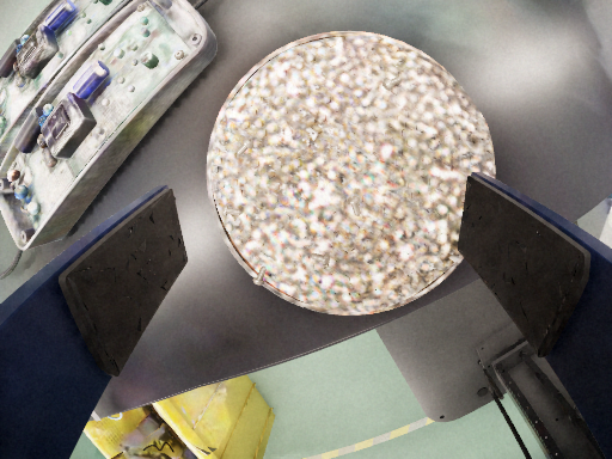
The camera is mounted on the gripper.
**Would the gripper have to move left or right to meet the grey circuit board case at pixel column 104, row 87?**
left

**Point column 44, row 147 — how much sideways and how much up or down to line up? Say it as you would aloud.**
seven inches left / one inch up

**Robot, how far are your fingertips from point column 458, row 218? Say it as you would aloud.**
three inches

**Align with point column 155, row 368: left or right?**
left

